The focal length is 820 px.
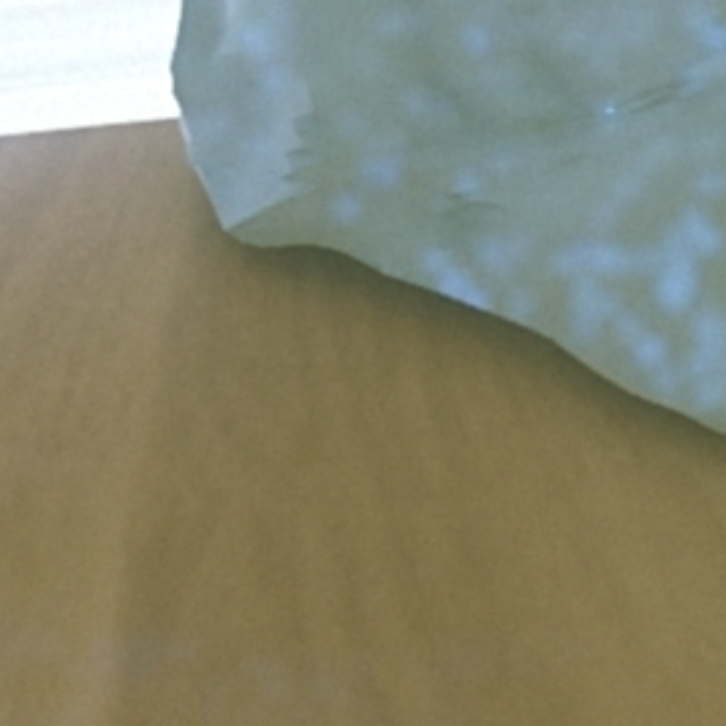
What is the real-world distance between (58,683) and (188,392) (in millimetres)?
56

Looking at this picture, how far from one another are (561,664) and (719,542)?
2.9cm

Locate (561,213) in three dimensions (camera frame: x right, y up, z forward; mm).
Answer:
(28, 21, 113)

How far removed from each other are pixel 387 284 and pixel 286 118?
0.037 meters

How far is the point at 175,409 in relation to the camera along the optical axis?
0.440ft

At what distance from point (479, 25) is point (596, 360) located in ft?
0.179

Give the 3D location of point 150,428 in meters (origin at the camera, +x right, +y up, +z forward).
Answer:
(-0.034, -0.011, 0.131)

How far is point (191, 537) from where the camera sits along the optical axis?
0.113 m

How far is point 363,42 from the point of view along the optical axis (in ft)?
0.422

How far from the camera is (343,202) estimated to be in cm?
14.3

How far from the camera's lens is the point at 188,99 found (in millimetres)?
173

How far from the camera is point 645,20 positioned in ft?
0.315

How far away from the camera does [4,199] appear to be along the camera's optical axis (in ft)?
0.655

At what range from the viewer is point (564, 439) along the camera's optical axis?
122 millimetres

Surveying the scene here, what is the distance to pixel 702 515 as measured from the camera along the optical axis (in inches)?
4.21

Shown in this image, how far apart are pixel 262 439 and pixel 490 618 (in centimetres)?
4.6

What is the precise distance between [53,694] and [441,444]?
0.216 ft

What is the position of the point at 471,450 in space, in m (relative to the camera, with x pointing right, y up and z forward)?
(0.016, -0.013, 0.122)
